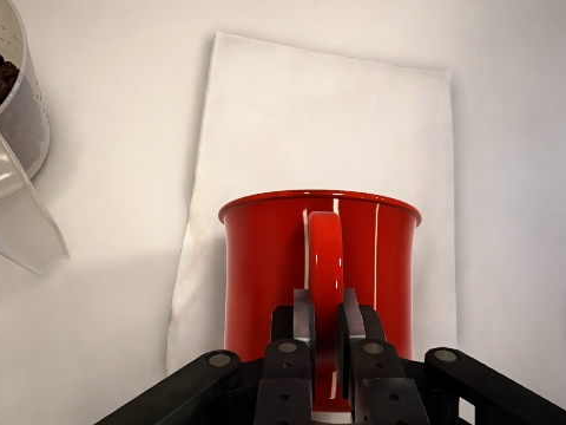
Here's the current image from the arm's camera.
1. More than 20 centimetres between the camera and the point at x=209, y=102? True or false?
true
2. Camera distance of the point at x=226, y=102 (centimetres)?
Looks like 31.3 centimetres.
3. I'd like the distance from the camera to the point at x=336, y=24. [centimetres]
Estimated at 34.8 centimetres.
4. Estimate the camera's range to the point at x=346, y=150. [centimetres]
About 31.8 centimetres from the camera.
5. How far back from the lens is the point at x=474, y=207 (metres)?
I'd estimate 0.331 metres.
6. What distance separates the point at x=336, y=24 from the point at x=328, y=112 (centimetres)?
Roughly 6.4 centimetres.
